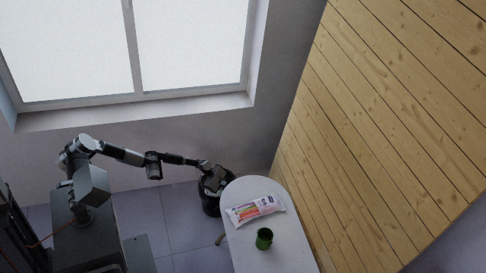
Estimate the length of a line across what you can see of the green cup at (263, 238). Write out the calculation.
Physical span ≈ 11.2 cm
Edge pixels: (262, 250), (266, 227)
Span in the image = √((266 - 262)² + (250 - 227)²) = 23 px
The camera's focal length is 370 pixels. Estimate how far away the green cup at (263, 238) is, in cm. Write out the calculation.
Depth = focal length × physical span / span in the image = 370 × 11.2 / 23 = 180.2 cm
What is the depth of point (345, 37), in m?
1.44
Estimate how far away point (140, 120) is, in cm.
205.0
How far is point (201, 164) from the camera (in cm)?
203.2
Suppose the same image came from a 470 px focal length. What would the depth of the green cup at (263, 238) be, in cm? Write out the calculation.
Depth = focal length × physical span / span in the image = 470 × 11.2 / 23 = 228.9 cm
